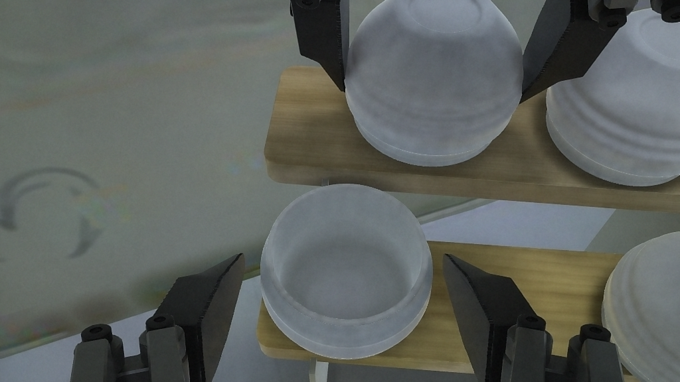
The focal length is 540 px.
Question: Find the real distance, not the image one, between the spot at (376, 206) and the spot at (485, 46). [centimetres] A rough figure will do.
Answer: 7 cm.

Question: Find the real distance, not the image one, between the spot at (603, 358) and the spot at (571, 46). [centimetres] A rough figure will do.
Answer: 8 cm.

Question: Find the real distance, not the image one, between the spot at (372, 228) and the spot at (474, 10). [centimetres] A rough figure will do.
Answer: 9 cm.

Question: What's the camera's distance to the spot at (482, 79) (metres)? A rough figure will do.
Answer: 0.16 m.

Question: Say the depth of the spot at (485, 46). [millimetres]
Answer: 158 mm.

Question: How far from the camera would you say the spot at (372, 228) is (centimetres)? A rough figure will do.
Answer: 21 cm.

